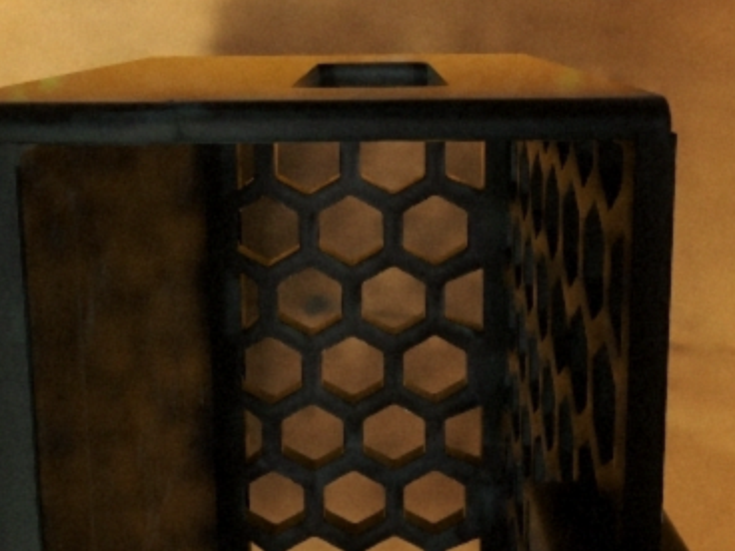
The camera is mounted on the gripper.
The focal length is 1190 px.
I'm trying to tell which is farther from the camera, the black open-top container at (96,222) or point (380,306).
Point (380,306), I'd say.
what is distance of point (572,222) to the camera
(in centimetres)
It's roughly 17.0 centimetres from the lens.
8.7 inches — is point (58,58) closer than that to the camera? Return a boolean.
false
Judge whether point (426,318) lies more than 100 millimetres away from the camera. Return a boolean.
true
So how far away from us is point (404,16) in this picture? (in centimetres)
I'd say 29.0 centimetres.
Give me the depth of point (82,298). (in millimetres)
About 148 millimetres.
